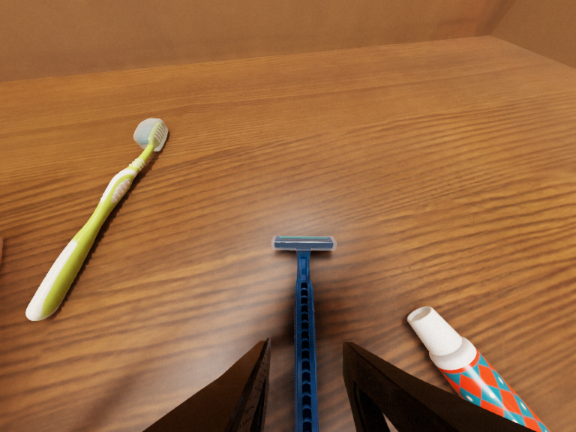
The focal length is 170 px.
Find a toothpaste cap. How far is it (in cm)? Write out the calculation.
Location: (443, 343)
Endpoints: (422, 342), (444, 320)
Size in pixels = sqrt((444 - 422)^2 + (342 - 320)^2) = 31 px
Physical size: about 1.7 cm
Distance from the camera = focal length * physical size / size in pixels = 170 * 1.7 / 31 = 9.3 cm
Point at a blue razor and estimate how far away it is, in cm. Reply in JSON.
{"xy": [307, 419], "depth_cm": 7.9}
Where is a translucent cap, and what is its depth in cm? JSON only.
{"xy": [146, 130], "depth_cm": 16.9}
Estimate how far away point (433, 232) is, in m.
0.14
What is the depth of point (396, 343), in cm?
10.1
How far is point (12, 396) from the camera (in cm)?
8.8
